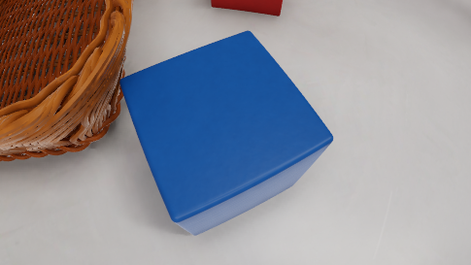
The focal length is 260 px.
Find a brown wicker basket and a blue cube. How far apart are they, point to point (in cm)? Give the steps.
Brown wicker basket: at (74, 110), depth ≈ 6.7 cm
Blue cube: at (211, 140), depth ≈ 6.9 cm
Difference across the image ≈ 3.9 cm
Depth difference = 6.9 - 6.7 = 0.2 cm
Total distance = sqrt(difference across the image^2 + depth difference^2) = sqrt(3.9^2 + 0.2^2) = 3.9 cm
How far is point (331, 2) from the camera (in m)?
0.18
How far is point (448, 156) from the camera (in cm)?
10.8
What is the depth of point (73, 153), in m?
0.12
